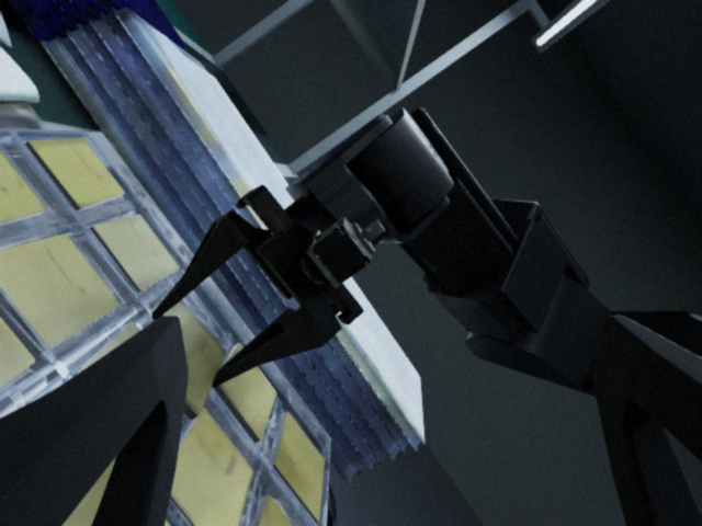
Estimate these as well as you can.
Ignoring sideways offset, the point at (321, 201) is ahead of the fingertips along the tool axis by 290 mm.
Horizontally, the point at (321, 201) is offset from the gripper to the left.
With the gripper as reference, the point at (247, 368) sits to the left.
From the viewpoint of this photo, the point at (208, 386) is 436 mm away.
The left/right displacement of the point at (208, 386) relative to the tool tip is 95 mm left.
